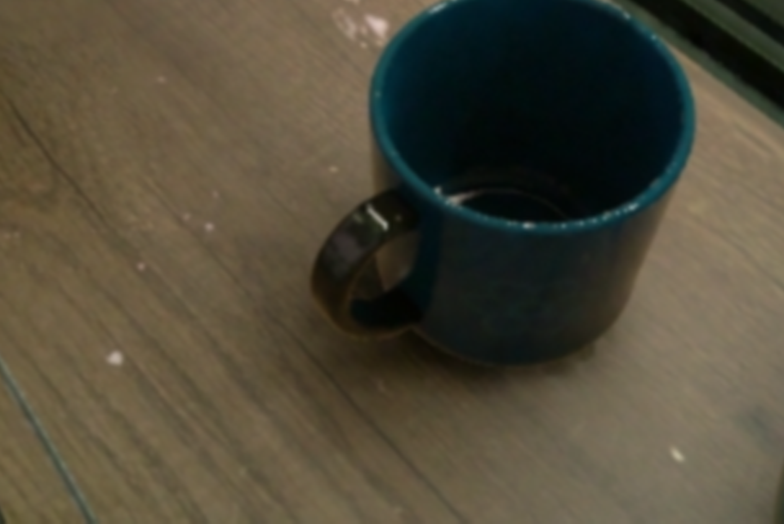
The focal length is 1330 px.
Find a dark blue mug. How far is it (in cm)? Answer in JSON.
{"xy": [504, 181], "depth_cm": 45.5}
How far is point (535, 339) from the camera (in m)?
0.397
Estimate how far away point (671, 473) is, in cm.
39.5
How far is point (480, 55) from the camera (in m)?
0.420
